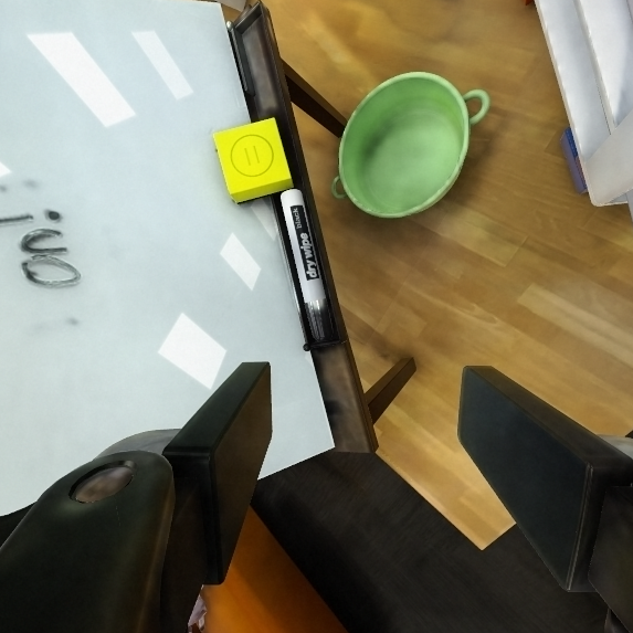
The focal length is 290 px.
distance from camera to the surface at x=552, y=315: 311 millimetres
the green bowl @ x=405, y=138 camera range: 365 millimetres
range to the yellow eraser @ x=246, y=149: 220 millimetres
